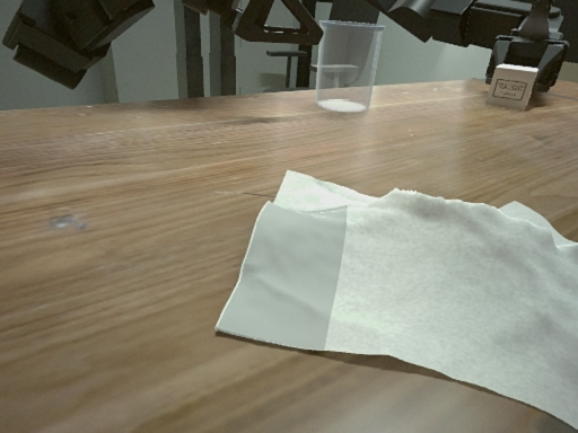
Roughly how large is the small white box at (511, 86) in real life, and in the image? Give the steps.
True size ≈ 6.3 cm
Endpoints: (505, 107), (518, 65)
Size in the image = √((518 - 505)² + (107 - 65)²) = 44 px
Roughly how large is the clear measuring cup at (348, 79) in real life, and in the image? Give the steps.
True size ≈ 9.4 cm
Endpoints: (346, 111), (352, 22)
Size in the image = √((352 - 346)² + (111 - 22)²) = 89 px
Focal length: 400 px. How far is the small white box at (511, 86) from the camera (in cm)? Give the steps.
Distance = focal length · true size / size in the image = 400 · 6.3 / 44 = 57.3 cm
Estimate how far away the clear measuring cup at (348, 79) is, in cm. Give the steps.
Distance = focal length · true size / size in the image = 400 · 9.4 / 89 = 42.2 cm
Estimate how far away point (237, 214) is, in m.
0.24
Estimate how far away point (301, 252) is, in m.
0.19
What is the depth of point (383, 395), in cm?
13.3
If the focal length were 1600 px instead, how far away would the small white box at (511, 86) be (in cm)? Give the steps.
Distance = focal length · true size / size in the image = 1600 · 6.3 / 44 = 229.1 cm
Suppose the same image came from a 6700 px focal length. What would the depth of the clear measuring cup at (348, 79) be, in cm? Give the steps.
Distance = focal length · true size / size in the image = 6700 · 9.4 / 89 = 707.6 cm
